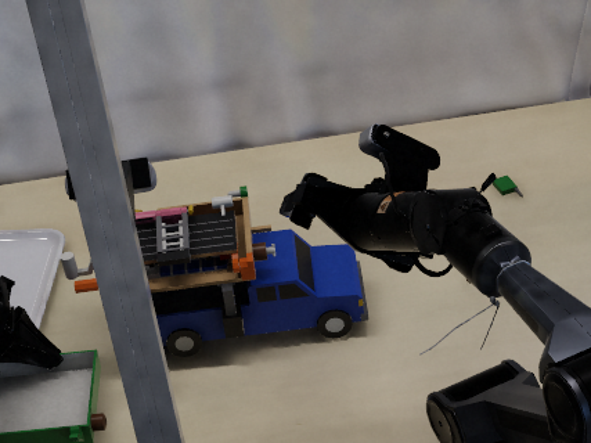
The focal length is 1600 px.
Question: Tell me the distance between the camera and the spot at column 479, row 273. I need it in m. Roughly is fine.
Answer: 1.4

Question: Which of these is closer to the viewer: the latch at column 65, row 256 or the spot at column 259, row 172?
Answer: latch at column 65, row 256

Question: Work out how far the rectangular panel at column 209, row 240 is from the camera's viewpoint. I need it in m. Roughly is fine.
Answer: 1.8

